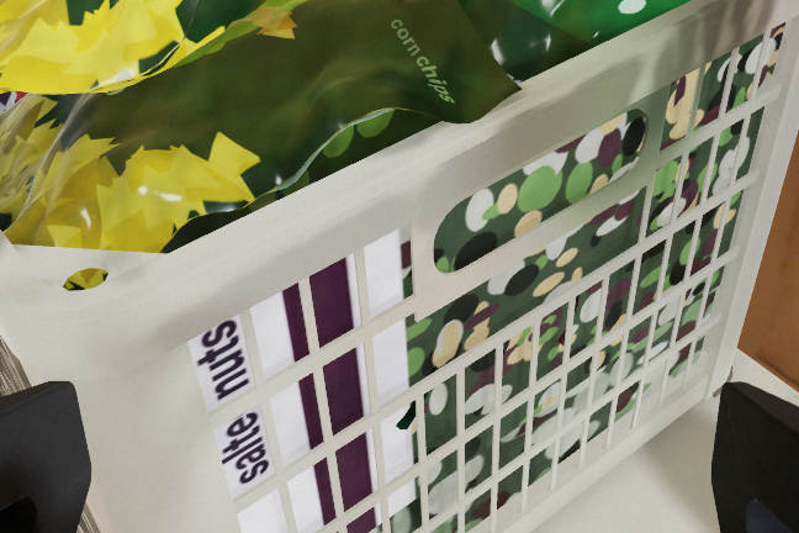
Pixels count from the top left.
Should you shift left or right to be lined up with the white snack crate seen at (153,394)?
=> With the gripper as reference, the white snack crate seen at (153,394) sits to the left.
Should you shift left or right to be lined up with point (1,117)?
=> With the gripper as reference, point (1,117) sits to the left.
Should you shift left or right to be lined up with point (735,286)?
=> With the gripper as reference, point (735,286) sits to the right.
